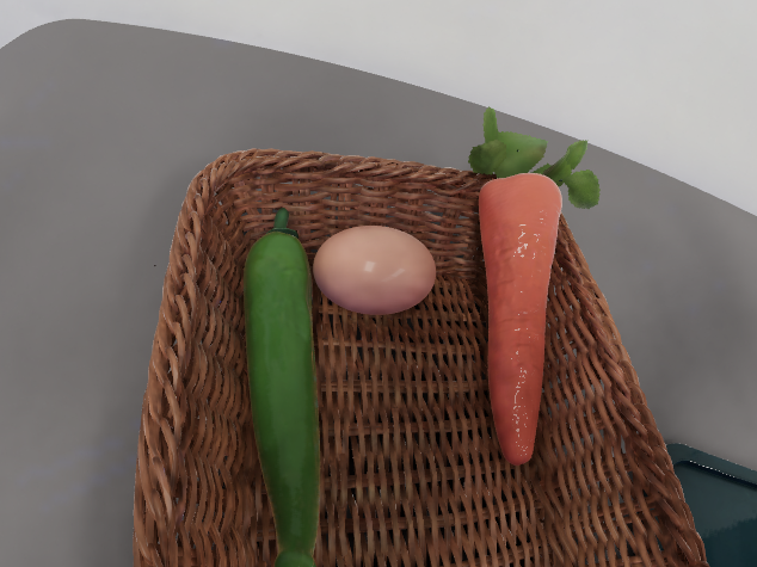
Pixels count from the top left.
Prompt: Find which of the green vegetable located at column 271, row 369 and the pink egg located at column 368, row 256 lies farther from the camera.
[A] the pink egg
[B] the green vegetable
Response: [A]

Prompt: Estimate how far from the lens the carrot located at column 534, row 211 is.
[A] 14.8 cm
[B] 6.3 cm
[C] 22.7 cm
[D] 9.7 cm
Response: [C]

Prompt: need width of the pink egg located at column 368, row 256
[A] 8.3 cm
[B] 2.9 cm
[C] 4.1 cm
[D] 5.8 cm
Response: [D]

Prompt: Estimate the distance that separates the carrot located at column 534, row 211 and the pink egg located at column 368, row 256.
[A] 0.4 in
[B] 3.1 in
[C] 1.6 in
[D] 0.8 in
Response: [B]

